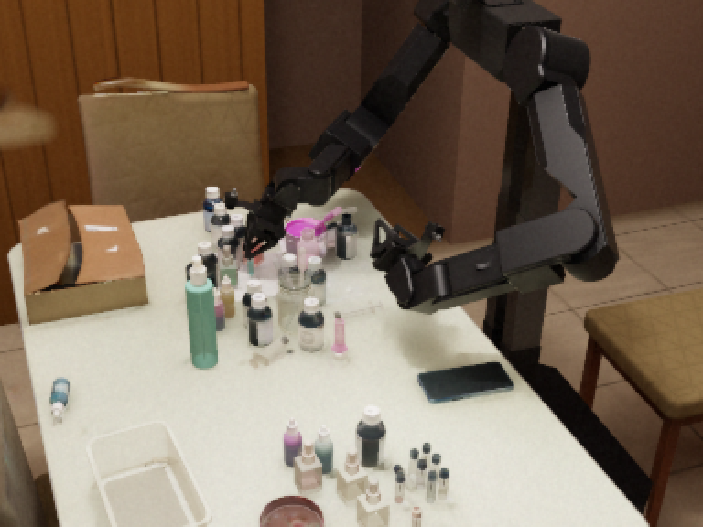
<question>For the dark bottle located at (312, 341) and the clear plastic container located at (114, 462), whose distance to the camera is larger?</question>
<answer>dark bottle</answer>
<question>Which sits further from the lens, the square glass bottle located at (376, 505) or the brown cardboard box located at (46, 231)?</question>
<answer>brown cardboard box</answer>
<question>Is the dark phone located at (476, 385) farther from the camera than the surface at (44, 505), or is it the other way around?</question>
<answer>surface at (44, 505)</answer>
<question>What distance is the surface at (37, 118) from the camera at? Measure in metres.</question>
<answer>3.05</answer>
